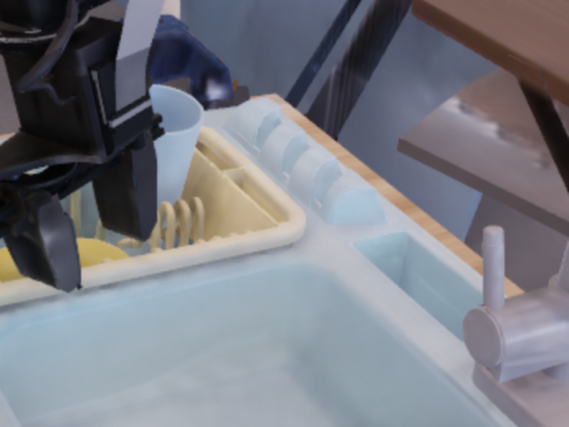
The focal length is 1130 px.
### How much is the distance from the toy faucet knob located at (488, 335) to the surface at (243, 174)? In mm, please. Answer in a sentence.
That's roughly 213 mm.

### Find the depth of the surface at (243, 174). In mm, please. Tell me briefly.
Roughly 610 mm.

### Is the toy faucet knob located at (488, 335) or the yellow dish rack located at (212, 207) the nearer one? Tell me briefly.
The toy faucet knob, by the look of it.

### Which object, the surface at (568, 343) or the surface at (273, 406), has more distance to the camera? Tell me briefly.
The surface at (273, 406), by depth.

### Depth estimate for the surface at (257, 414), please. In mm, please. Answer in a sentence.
It's roughly 533 mm from the lens.

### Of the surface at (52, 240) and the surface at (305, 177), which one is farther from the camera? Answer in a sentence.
That's the surface at (305, 177).

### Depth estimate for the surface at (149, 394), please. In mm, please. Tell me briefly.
Looks like 535 mm.

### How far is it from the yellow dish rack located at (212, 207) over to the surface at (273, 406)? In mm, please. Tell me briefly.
~122 mm

